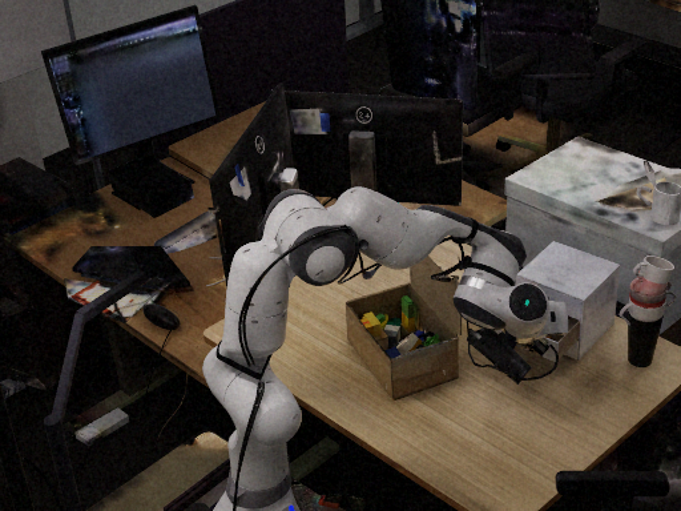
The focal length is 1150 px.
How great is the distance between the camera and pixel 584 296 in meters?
2.422

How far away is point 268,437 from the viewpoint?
79.50 inches

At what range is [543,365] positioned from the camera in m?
2.493

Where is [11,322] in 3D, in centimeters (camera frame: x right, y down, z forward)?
(-107.9, 22.0, 377.6)

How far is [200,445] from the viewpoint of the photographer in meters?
2.561

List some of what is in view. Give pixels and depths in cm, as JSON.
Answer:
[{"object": "large white box", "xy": [579, 174], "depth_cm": 307.1}, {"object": "flat sheet", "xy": [624, 188], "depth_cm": 298.7}, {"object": "computer mouse", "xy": [154, 312], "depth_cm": 303.4}, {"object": "mug", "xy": [669, 204], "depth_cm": 279.7}, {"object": "black cup", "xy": [644, 343], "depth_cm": 242.6}]

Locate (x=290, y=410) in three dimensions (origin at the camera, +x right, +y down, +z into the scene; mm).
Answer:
(-88, 272, 2025)

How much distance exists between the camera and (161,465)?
8.245 feet

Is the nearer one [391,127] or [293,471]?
[391,127]

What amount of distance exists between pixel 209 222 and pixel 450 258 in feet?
2.758

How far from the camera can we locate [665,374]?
244.7 centimetres

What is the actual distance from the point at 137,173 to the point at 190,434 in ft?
2.846

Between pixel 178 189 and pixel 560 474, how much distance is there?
1969 mm

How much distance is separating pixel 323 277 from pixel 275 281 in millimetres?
94

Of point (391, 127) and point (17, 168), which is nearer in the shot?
point (391, 127)

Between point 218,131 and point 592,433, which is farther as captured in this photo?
point 218,131

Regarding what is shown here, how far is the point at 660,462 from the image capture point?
9.714 ft

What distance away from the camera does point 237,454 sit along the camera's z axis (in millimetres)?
2137
